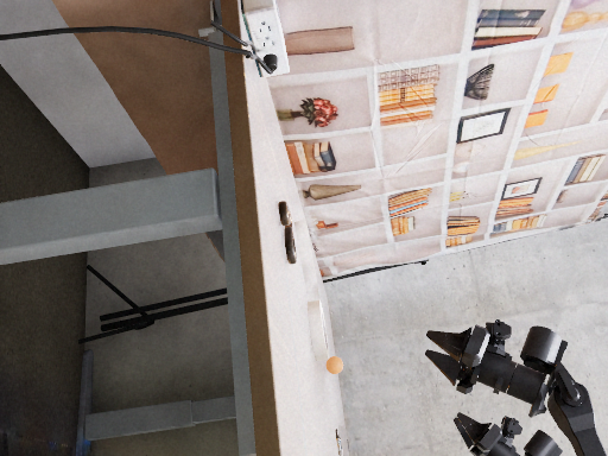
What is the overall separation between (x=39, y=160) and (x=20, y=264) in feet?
1.328

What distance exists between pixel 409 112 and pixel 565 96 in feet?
1.018

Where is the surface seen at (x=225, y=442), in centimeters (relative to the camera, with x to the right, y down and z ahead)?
(-25.5, 69.1, 206.0)

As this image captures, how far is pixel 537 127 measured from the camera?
1355mm

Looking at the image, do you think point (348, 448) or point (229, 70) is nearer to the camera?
point (229, 70)

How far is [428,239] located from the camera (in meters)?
1.934

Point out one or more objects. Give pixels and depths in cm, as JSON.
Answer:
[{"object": "white power strip box", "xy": [264, 13], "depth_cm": 87.5}, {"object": "masking tape", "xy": [316, 315], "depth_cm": 119.8}, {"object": "scissors", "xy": [285, 222], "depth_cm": 92.3}]

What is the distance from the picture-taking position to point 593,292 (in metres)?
2.128

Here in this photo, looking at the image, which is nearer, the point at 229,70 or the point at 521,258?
the point at 229,70

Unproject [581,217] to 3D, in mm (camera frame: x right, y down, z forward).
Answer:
(872, -32, 2010)

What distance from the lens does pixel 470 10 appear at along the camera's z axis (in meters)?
0.973

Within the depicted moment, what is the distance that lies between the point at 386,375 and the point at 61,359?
41.46 inches

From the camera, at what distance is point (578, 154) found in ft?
5.010

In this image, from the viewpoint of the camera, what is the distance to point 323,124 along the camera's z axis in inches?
49.02

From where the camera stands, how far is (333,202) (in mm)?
1569

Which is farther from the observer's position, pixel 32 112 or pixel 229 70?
pixel 32 112

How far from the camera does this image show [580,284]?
2.145 m

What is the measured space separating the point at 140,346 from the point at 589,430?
1.579 metres
